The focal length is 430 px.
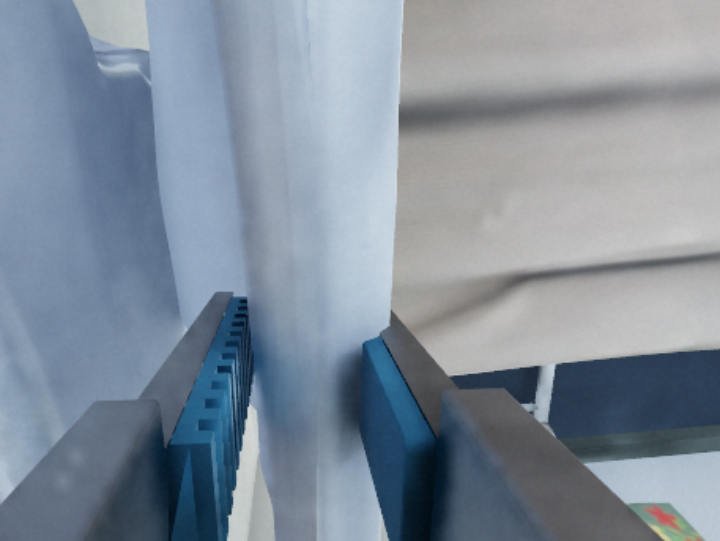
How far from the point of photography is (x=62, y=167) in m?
0.135

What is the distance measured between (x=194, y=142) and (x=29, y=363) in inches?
4.09

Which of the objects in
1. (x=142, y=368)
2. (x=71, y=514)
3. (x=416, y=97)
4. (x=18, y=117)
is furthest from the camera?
(x=416, y=97)

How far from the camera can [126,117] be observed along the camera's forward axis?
0.726 feet

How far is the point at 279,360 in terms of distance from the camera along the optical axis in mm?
61

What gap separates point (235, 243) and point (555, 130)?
813 mm

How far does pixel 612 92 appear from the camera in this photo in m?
0.788

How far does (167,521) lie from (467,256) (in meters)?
0.882

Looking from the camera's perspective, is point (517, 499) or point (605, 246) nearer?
point (517, 499)

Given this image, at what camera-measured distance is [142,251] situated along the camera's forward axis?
0.775 ft

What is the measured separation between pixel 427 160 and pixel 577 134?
0.886ft

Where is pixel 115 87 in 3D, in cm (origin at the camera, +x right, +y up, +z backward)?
(-13.1, 9.7, -21.3)

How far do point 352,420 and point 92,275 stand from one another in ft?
0.444

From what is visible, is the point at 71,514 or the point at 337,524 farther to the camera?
the point at 337,524

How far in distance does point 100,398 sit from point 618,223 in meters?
0.982

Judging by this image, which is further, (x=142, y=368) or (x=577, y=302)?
(x=577, y=302)

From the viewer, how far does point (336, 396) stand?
0.063 metres

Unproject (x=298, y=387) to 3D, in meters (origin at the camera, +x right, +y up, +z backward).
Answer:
(-0.010, -0.017, -0.062)

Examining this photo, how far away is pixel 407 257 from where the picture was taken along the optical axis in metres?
0.881

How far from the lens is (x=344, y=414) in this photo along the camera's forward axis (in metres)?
0.065

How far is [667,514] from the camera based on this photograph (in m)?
0.978

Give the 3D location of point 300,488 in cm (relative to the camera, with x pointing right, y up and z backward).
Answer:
(-1.0, -3.6, -6.8)

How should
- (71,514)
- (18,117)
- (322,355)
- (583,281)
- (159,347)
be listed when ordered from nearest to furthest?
(71,514) → (322,355) → (18,117) → (159,347) → (583,281)
